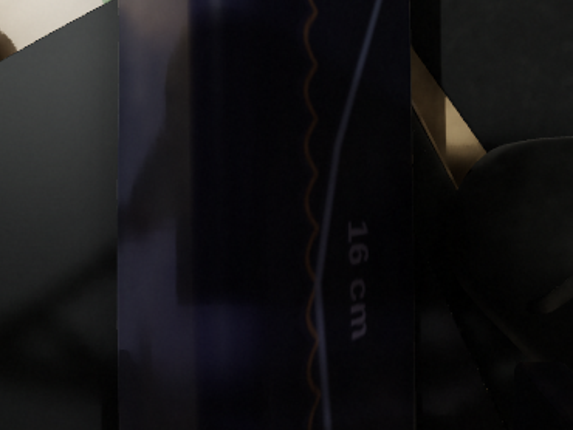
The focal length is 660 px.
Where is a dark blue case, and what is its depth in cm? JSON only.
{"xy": [264, 402], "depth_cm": 10.1}
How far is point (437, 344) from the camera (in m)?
0.15
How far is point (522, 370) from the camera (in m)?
0.10
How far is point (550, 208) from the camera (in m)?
0.14
